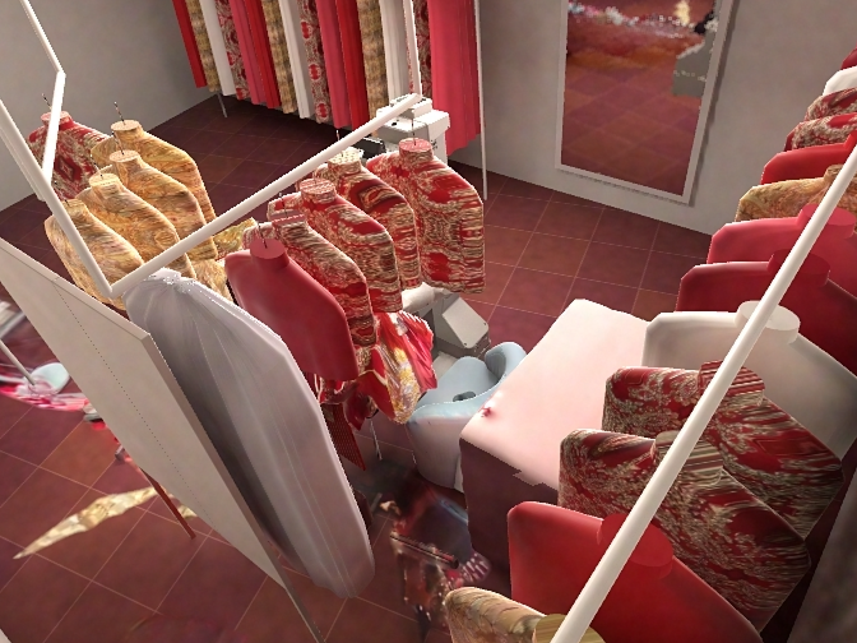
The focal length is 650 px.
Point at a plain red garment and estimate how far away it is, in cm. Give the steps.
Location: (259, 273)
Endpoints: (238, 251), (358, 376)
Size in pixels = √((358 − 238)² + (376 − 251)²) = 173 px
True size ≈ 45.1 cm
Depth = focal length × true size / size in pixels = 650 × 45.1 / 173 = 169.5 cm
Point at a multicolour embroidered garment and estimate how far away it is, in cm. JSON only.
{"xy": [388, 407], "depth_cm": 248.3}
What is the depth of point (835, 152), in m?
1.675
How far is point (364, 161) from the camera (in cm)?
260.8
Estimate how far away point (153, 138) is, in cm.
222.2
